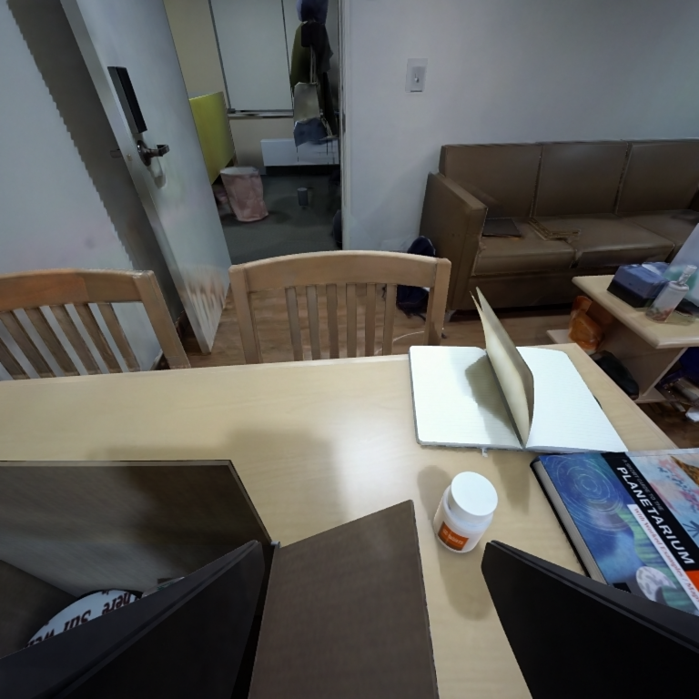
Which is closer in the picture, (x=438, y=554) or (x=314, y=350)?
(x=438, y=554)

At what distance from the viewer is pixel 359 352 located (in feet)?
5.829

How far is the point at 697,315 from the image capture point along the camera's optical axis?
1243mm

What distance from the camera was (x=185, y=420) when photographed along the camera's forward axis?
498mm

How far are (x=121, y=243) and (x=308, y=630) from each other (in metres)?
1.672

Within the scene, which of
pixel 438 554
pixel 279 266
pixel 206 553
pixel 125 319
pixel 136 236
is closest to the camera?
pixel 206 553

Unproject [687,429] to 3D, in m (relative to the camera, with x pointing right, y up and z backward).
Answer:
(1.446, -0.341, -1.382)

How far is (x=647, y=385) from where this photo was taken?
4.417 ft

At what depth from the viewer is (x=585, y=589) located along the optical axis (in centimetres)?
5.5

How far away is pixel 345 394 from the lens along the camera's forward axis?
21.05 inches

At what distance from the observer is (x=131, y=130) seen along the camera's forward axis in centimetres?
113.7

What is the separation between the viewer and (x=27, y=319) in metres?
0.938

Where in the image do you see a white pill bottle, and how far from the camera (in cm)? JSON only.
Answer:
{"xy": [460, 534], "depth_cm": 32.6}

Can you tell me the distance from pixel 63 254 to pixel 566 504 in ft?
4.850

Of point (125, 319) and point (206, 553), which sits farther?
point (125, 319)

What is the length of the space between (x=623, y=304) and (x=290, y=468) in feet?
5.083

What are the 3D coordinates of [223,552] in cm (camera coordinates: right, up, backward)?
(-7.9, -12.8, -20.3)

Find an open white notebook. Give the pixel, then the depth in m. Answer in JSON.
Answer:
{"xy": [540, 385], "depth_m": 0.522}

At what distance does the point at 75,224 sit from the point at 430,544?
4.810 ft
